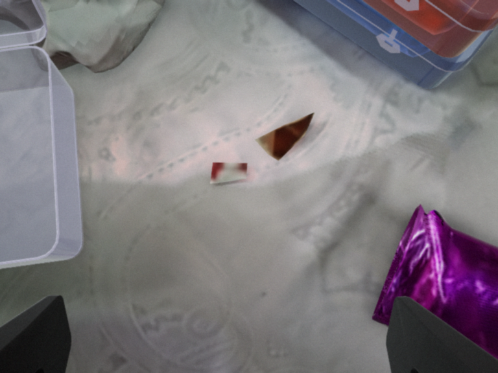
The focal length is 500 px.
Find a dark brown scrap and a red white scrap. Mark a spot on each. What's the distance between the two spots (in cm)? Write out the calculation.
Dark brown scrap: pixel (270, 142), depth ≈ 25.2 cm
Red white scrap: pixel (220, 169), depth ≈ 24.8 cm
Gap in the image plane ≈ 2.9 cm
Depth gap = 25.2 - 24.8 = 0.4 cm
Straight-line distance = √(gap in the image plane² + depth gap²) = √(2.9² + 0.4²) = 2.9 cm
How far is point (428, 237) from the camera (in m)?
0.225
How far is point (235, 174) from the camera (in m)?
0.248
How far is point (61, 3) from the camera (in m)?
0.231
